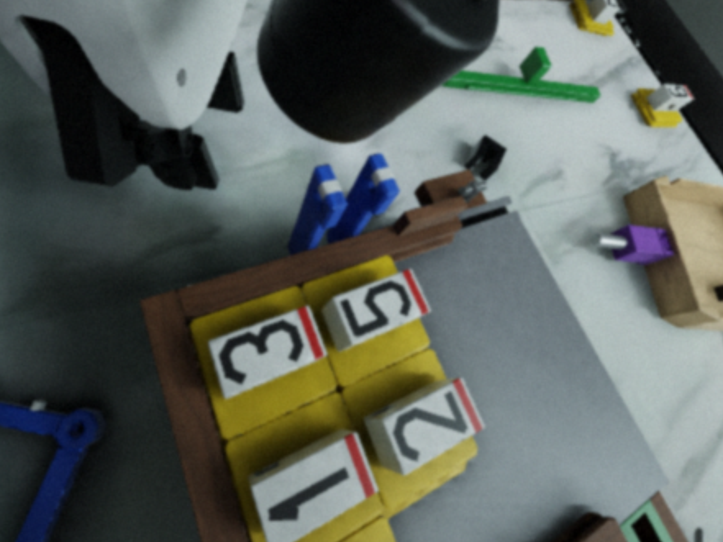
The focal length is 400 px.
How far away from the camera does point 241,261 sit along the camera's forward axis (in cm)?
27.1

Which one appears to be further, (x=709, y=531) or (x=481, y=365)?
(x=709, y=531)

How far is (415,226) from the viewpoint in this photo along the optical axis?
0.196 meters

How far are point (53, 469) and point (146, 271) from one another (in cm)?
10.9

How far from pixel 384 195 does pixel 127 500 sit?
0.207 metres

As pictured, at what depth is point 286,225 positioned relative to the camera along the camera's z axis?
0.945 ft

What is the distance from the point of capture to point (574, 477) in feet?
0.665

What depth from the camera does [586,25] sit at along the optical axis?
1.561 feet

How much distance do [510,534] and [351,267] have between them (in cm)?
13.5

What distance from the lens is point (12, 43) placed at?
0.333ft

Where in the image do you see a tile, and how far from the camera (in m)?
[658,112], 0.450 m

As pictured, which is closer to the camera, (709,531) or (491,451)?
(491,451)

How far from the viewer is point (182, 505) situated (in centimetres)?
22.4

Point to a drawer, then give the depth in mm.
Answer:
(697, 216), 422 mm

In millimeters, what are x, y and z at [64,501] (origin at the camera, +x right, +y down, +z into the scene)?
(-146, 111, 208)

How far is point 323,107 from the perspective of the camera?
0.214 ft

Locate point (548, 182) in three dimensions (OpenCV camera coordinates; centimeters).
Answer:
(18.2, -9.1, 37.9)

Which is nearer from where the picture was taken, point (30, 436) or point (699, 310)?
point (30, 436)

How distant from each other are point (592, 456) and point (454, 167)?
0.236 meters
